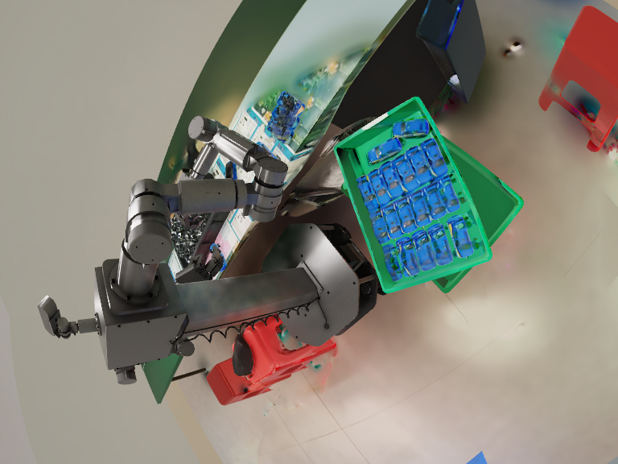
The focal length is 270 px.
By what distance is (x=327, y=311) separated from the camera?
1185mm

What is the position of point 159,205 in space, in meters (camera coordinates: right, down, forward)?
(-0.283, -0.050, 0.462)

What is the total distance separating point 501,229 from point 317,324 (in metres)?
0.886

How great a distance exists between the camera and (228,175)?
3.523ft

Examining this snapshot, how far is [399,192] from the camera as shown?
861 mm

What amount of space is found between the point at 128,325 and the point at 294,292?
0.681 metres

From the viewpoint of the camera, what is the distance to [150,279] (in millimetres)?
530

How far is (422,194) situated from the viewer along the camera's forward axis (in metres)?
0.810

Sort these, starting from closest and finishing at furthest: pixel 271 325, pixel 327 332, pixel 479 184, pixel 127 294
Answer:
pixel 127 294 → pixel 479 184 → pixel 327 332 → pixel 271 325

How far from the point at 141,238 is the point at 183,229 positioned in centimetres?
88.1

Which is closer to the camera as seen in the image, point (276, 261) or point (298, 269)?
point (298, 269)

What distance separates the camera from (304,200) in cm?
113.7

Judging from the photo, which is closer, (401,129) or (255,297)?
(401,129)

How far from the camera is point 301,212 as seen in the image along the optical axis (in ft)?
3.728

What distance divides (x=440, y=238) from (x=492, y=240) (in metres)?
0.168

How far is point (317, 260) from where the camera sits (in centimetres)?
122.2

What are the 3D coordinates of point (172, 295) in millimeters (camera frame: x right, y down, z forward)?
(-366, 169, 654)

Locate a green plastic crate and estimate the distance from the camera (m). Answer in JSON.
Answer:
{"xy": [357, 151], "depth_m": 0.975}
